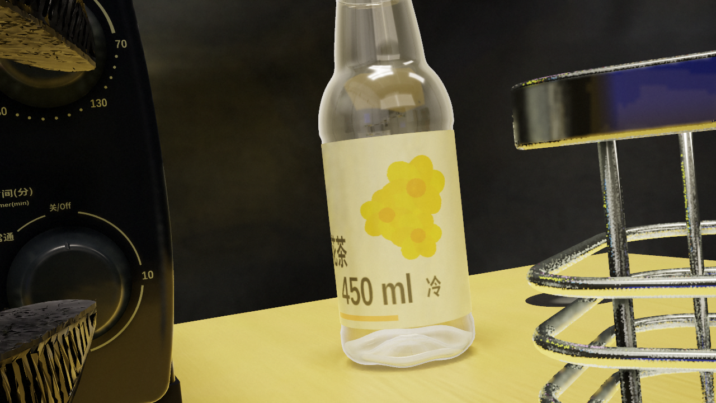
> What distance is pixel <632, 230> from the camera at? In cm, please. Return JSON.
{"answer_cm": 18.3}
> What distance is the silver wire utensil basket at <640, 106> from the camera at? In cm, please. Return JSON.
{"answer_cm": 11.4}
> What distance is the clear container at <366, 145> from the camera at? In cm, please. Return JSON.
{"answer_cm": 37.3}
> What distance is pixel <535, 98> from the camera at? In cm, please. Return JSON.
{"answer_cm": 12.5}
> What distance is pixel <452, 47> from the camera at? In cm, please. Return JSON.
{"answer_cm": 83.3}
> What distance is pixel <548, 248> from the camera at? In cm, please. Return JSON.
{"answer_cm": 81.8}
